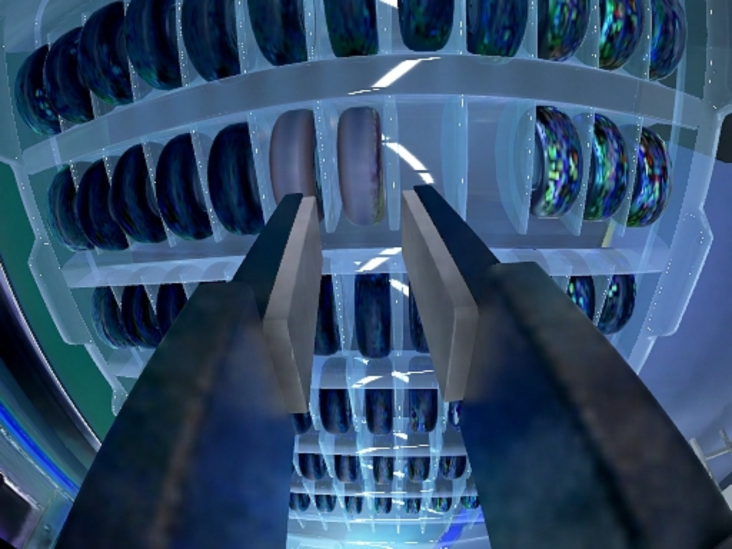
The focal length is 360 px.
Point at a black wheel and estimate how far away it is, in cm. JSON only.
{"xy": [362, 130], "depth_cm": 10.7}
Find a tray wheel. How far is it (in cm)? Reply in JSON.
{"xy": [93, 56], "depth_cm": 8.4}
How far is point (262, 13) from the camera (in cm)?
8.2
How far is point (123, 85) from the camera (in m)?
0.100
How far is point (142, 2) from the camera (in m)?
0.078
